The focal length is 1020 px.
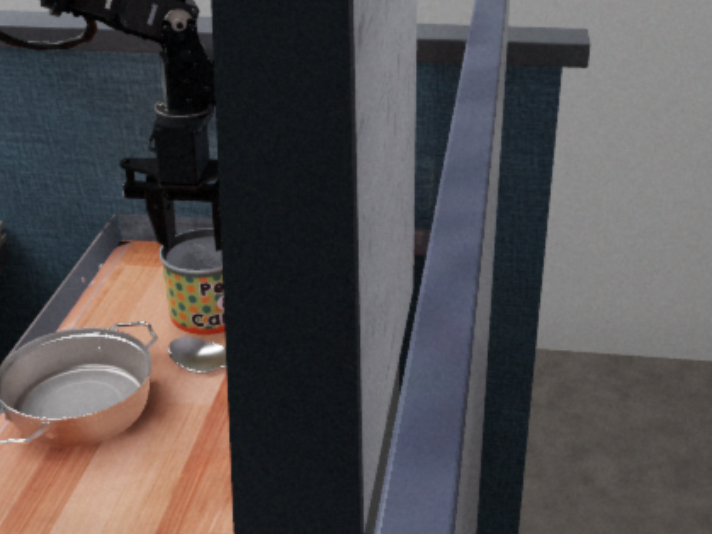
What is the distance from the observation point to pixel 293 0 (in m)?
0.374

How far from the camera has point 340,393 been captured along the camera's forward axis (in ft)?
1.522

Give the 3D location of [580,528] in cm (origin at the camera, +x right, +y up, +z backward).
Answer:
(40.8, -47.4, -182.5)

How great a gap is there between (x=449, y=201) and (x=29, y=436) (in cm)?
58.6

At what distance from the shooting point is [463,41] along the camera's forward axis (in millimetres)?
808

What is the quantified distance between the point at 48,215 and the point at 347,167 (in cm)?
61.2

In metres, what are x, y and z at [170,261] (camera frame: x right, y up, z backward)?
(-0.145, 0.004, -0.807)

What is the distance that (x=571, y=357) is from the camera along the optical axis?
2.271 metres

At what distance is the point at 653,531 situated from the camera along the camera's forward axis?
181.3 centimetres

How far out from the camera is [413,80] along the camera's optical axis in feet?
2.471

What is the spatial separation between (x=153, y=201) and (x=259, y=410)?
332mm

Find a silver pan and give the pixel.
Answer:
[45, 373]

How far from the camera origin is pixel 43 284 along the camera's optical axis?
99.1 cm

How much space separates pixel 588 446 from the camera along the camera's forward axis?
201.4 centimetres
